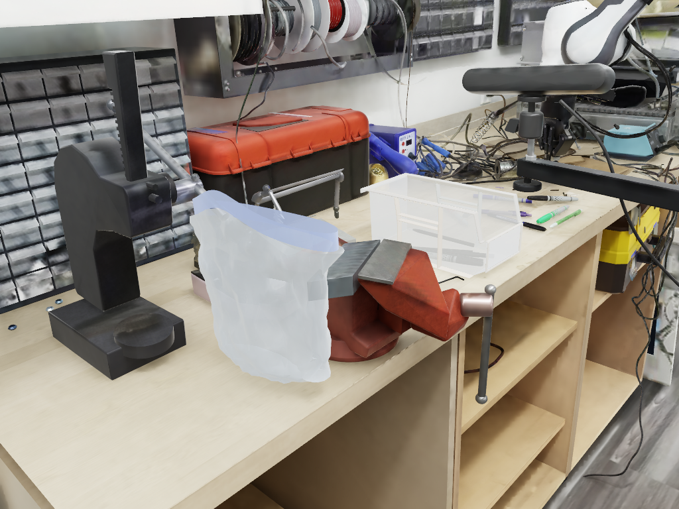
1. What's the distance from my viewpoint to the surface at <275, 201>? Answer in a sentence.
The estimated depth of the surface at <275, 201> from the camera is 3.5 feet.
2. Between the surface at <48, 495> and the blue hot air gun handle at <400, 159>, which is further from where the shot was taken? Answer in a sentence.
Between the blue hot air gun handle at <400, 159> and the surface at <48, 495>, the object deeper in the scene is the blue hot air gun handle at <400, 159>.
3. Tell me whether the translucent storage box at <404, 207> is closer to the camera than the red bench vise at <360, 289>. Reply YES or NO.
NO.
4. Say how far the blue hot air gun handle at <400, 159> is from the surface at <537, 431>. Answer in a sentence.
The surface at <537, 431> lies at a distance from the blue hot air gun handle at <400, 159> of about 2.6 feet.
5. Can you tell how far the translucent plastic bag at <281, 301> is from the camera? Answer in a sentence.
In camera coordinates, the translucent plastic bag at <281, 301> has a depth of 2.3 feet.
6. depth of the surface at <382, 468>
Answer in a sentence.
The range from the camera to the surface at <382, 468> is 4.1 feet.
